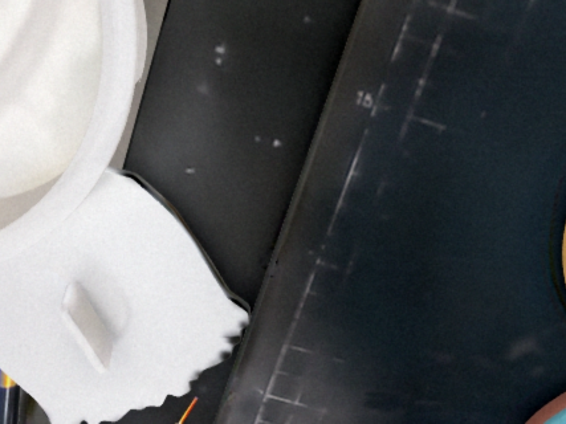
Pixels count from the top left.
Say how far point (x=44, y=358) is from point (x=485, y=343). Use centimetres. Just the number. 14.3
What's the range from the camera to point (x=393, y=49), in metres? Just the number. 0.157
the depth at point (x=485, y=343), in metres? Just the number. 0.185
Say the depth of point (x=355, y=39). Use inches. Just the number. 6.1
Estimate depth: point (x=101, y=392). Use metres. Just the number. 0.185
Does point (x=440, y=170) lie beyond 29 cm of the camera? Nope.
